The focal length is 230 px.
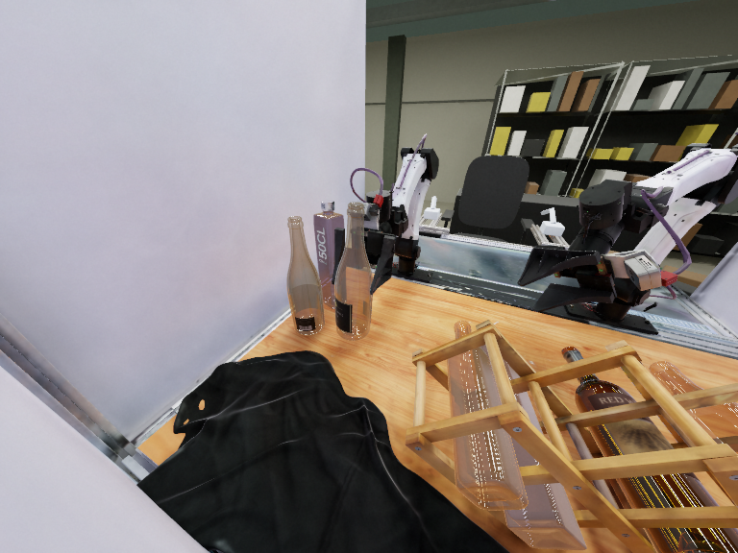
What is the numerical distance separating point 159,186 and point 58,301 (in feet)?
0.701

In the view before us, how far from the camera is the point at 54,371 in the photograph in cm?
31.4

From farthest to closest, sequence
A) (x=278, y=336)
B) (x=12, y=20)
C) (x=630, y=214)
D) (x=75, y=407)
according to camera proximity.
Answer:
(x=278, y=336), (x=630, y=214), (x=75, y=407), (x=12, y=20)

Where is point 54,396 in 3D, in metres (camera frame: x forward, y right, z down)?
(0.326, -0.438, 0.168)

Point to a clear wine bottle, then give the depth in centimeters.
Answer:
[356, 283], 45.5 centimeters

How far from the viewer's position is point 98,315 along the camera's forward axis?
0.362 m

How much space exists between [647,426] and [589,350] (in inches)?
12.71

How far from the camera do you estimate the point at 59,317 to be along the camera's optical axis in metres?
0.326

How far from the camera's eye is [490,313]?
2.312 ft

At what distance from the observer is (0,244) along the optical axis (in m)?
0.273

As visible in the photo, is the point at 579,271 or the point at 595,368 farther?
the point at 579,271

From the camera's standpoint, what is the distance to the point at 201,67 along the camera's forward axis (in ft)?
1.352

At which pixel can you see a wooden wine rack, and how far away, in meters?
(661, 403), 0.225 meters

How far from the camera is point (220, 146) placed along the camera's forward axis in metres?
0.471

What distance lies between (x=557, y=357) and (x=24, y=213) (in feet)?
3.134

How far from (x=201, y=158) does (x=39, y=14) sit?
20.1cm

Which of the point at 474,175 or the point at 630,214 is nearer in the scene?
the point at 630,214

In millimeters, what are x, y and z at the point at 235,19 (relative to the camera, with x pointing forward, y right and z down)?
(445, -253, -489)

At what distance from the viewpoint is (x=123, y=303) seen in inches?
15.22
